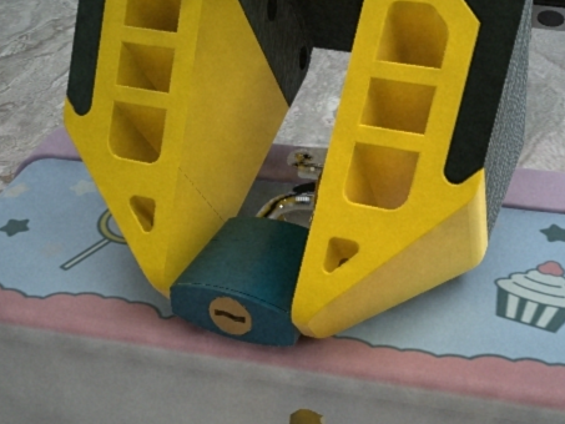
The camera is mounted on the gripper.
Can you tell me which is farther away, the dark teal padlock at (236, 273) or the point at (546, 25)?
point at (546, 25)
the depth at the point at (378, 228), in cm? Just the number.
13.2
If I'm looking through this camera, how far away is the point at (437, 115), in cm? Just the number.
13.0
The dark teal padlock at (236, 273) to the point at (546, 25), how far, in cm? Just the number.
9.5
Distance from camera: which is greater, the point at (236, 161) or the point at (150, 183)?
point at (236, 161)
How far away from the viewer does the point at (407, 225) sit, in cm? Just the number.
13.1
